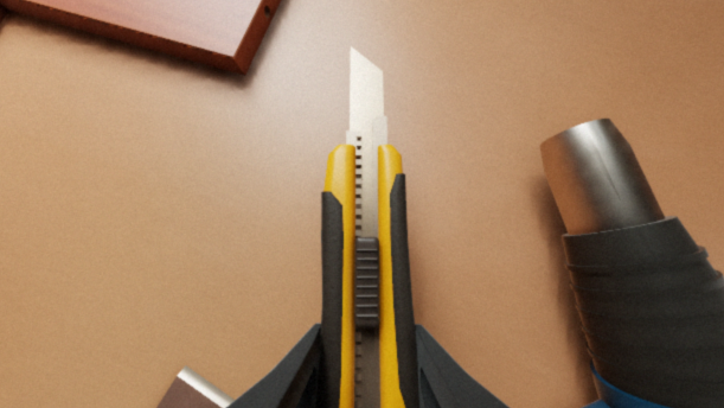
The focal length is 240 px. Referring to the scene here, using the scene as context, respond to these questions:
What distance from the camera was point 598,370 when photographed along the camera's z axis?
121mm

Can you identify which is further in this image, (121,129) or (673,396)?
(121,129)

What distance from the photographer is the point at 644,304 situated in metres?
0.101

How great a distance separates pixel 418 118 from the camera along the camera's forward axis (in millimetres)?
178

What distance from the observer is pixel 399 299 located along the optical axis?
9.3cm

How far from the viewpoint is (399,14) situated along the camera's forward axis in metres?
0.197

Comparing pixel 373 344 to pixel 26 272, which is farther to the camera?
pixel 26 272

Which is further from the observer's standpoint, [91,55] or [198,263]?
[91,55]

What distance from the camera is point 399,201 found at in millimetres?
101

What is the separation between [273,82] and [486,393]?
0.700 feet

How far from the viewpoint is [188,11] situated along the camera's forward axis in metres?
0.181

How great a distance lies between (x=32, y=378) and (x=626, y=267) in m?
0.326

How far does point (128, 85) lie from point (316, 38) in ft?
0.490

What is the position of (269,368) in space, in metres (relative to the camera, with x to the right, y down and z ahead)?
(-0.055, 0.099, 0.148)

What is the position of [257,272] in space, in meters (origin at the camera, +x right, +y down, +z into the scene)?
(-0.067, 0.044, 0.160)

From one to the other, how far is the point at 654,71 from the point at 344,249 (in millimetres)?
273

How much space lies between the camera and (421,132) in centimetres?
17.6
